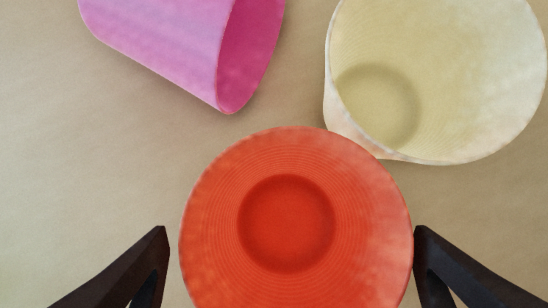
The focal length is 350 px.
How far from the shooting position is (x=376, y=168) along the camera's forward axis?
120 millimetres

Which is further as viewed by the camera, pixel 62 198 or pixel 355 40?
pixel 62 198

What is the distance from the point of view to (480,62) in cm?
15.1

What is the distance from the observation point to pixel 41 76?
209mm

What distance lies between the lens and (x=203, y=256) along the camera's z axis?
0.131 m

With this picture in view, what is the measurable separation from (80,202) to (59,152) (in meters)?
0.032

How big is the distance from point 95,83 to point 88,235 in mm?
89

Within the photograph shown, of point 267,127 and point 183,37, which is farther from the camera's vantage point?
point 267,127

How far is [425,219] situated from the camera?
0.660ft

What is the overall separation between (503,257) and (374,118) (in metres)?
0.106

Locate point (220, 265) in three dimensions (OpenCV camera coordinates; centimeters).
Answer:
(-2.2, 4.6, 14.5)

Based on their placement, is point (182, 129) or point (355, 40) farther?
point (182, 129)

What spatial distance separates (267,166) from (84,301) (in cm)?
9.9

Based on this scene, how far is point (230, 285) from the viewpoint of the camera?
142 mm

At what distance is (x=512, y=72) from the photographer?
13.6 cm

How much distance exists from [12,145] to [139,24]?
11.9 centimetres

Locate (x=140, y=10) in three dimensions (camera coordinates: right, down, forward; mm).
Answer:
(-57, -61, 150)

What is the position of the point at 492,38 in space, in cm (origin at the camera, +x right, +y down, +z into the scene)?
(8.8, -4.7, 14.2)

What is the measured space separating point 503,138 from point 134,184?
0.180 meters

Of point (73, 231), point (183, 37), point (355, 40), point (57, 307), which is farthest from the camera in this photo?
point (73, 231)

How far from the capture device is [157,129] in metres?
0.206

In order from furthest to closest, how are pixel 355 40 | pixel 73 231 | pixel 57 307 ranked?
1. pixel 73 231
2. pixel 355 40
3. pixel 57 307

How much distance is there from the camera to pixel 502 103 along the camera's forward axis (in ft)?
0.448
